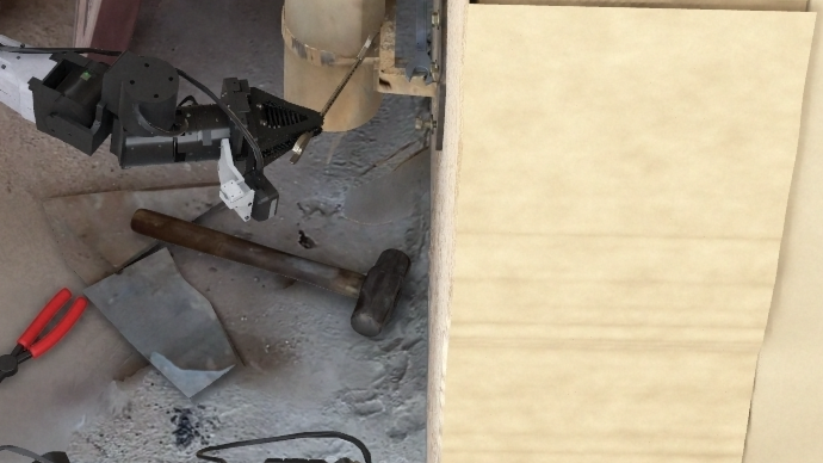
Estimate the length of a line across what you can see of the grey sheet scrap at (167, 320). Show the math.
Actual size ≈ 9.8 cm
Opposite edges: (133, 347), (202, 295)
Apparent size = √((202 − 133)² + (347 − 295)²) = 86 px
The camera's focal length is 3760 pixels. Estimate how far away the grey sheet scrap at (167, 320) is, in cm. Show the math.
Distance from the camera = focal length × actual size / apparent size = 3760 × 9.8 / 86 = 428.5 cm
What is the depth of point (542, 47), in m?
3.272
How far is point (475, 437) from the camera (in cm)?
372.5
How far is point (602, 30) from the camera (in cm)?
325.7
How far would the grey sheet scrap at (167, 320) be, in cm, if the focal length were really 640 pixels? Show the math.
Distance from the camera = focal length × actual size / apparent size = 640 × 9.8 / 86 = 72.9 cm
